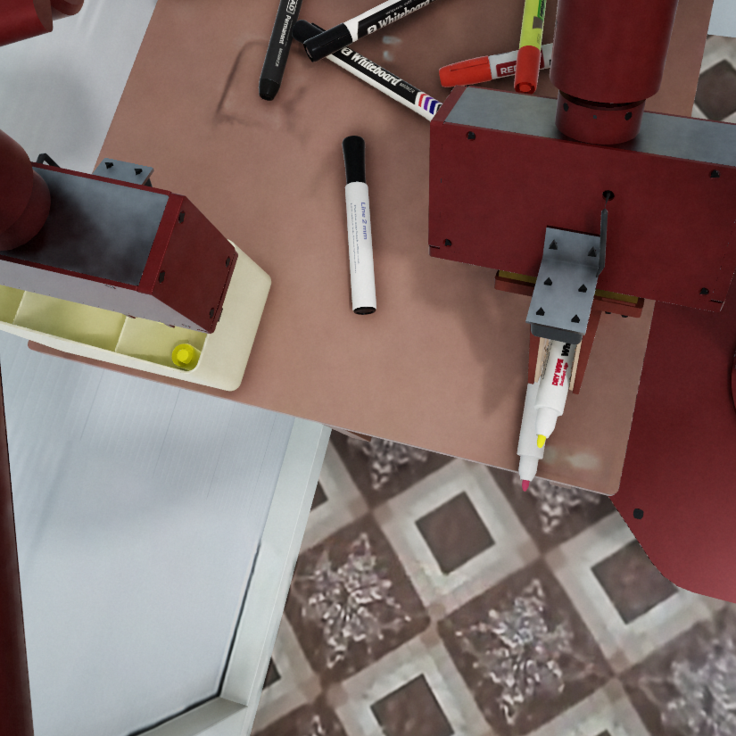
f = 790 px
What's the distance to point (465, 496) from the camera position? 126.6 cm
Distance of point (311, 516) from the lens? 131.8 cm
What depth would a depth sensor at the camera report for point (622, 659)? 116.6 cm
How far would I have to move to get from point (209, 154) to point (401, 45) in a straight line? 16.7 cm
Which has more distance from the camera: point (386, 177) or point (207, 654)? point (207, 654)
